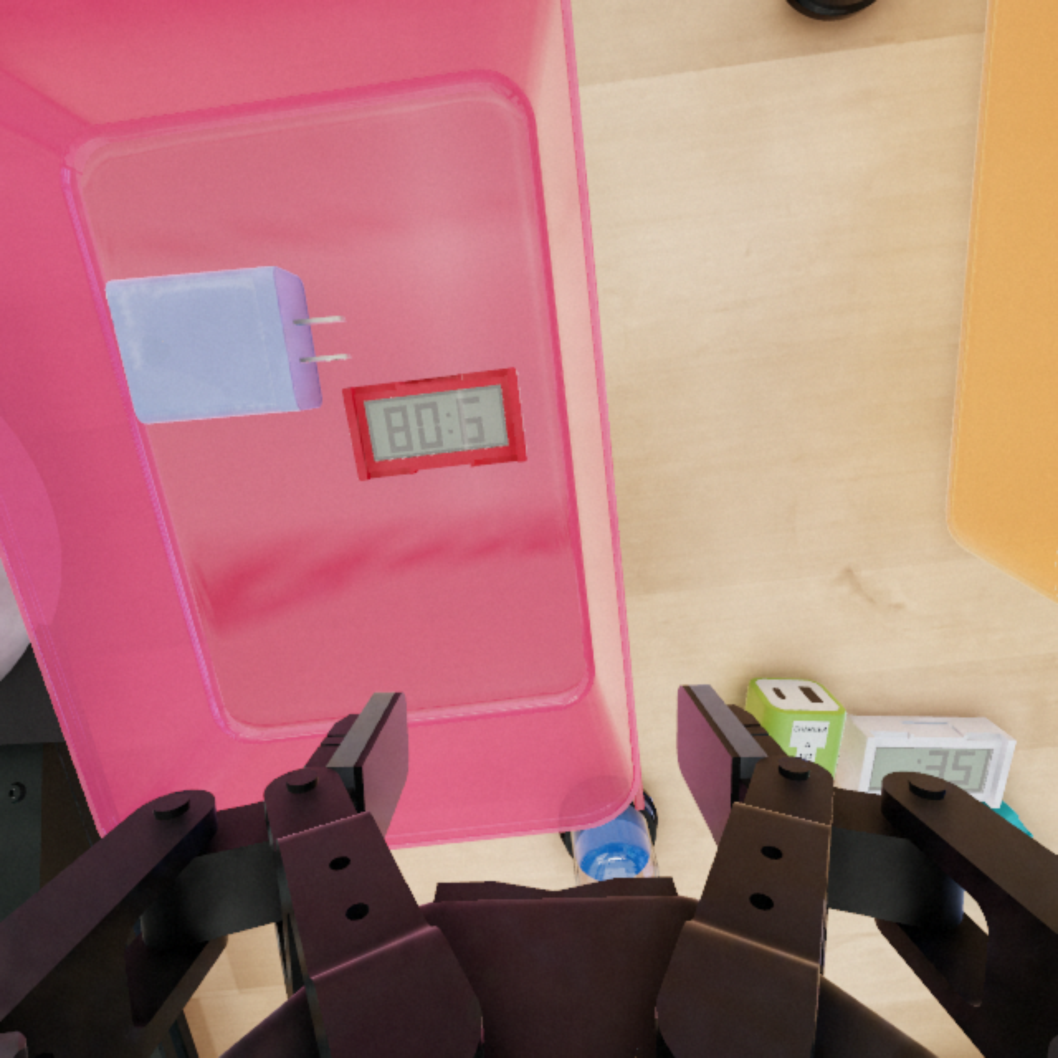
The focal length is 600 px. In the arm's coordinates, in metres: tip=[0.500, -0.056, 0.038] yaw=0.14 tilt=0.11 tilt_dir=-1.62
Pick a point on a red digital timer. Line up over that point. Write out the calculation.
Red digital timer: at (417, 437)
Going straight down, the gripper lands at: (539, 583)
Offset right in the picture ≈ -0.044 m
Offset up in the picture ≈ 0.063 m
Picture right, in the arm's axes = (cos(yaw), sin(yaw)) = (cos(0.14), sin(0.14)) = (0.990, 0.140)
Picture up, in the arm's axes = (-sin(yaw), cos(yaw)) = (-0.140, 0.990)
Move = offset right × picture right + offset up × picture up = -0.044 × (0.990, 0.140) + 0.063 × (-0.140, 0.990) = (-0.052, 0.056) m
Goal = tip + move = (0.500, -0.056) + (-0.052, 0.056) = (0.448, 0.000) m
Distance to move = √((-0.052)² + 0.056²) = 0.076 m
Lined up already (within 0.02 m)? 0.076 ≥ 0.02, so no
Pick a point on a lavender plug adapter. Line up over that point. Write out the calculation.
Lavender plug adapter: at (167, 362)
Going straight down, the gripper lands at: (539, 583)
Offset right in the picture ≈ -0.123 m
Offset up in the picture ≈ 0.090 m
Picture right, in the arm's axes = (cos(yaw), sin(yaw)) = (cos(0.14), sin(0.14)) = (0.990, 0.140)
Picture up, in the arm's axes = (-sin(yaw), cos(yaw)) = (-0.140, 0.990)
Move = offset right × picture right + offset up × picture up = -0.123 × (0.990, 0.140) + 0.090 × (-0.140, 0.990) = (-0.134, 0.072) m
Goal = tip + move = (0.500, -0.056) + (-0.134, 0.072) = (0.366, 0.016) m
Distance to move = √((-0.134)² + 0.072²) = 0.152 m
Lined up already (within 0.02 m)? 0.152 ≥ 0.02, so no
